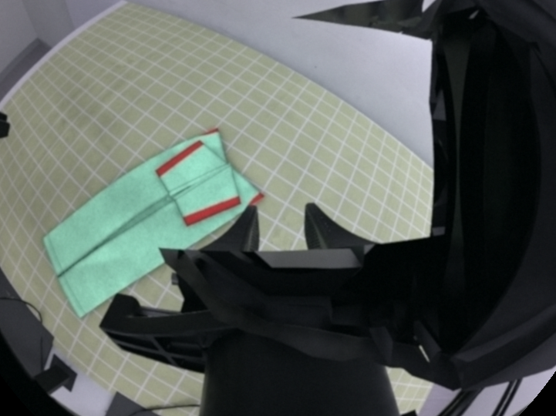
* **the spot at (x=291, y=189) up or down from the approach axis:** Down.
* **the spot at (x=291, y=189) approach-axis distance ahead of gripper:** 10.1 inches.
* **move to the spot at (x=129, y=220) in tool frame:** 9.3 inches left, then 4.4 inches down, then 6.0 inches forward.
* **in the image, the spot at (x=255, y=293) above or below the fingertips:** Below.
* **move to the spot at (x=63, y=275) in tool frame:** 14.1 inches left, then 6.6 inches down, then 2.0 inches forward.
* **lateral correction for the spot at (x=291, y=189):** 1.2 inches right.
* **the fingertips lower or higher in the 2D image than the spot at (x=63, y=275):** Higher.
